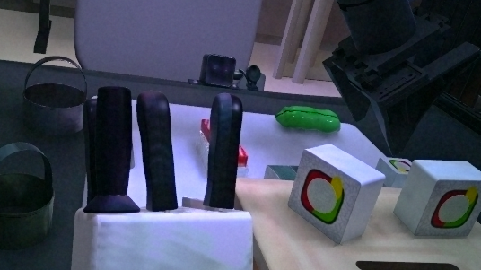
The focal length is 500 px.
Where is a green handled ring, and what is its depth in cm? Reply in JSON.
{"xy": [4, 226], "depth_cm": 35.2}
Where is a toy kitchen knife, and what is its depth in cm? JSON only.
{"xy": [160, 115], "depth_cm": 21.7}
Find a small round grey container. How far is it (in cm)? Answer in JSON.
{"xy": [44, 104], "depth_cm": 57.7}
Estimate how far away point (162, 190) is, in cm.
21.4
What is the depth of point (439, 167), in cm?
26.8
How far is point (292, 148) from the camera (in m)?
0.591
